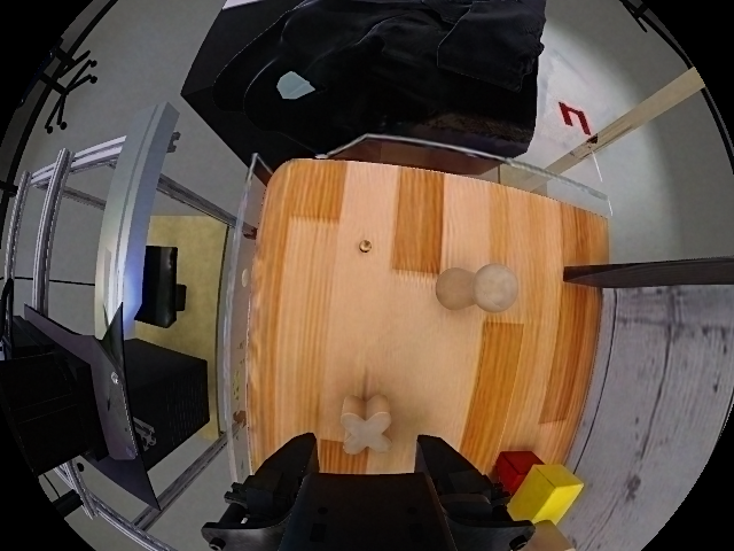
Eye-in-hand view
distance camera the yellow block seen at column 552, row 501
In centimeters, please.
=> 8.4
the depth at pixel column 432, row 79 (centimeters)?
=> 21.0
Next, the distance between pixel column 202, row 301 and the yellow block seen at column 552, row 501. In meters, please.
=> 0.636
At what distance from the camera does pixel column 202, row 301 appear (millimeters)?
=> 513
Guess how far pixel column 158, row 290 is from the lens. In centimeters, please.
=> 16.7
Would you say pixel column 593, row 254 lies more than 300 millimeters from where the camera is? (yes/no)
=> No
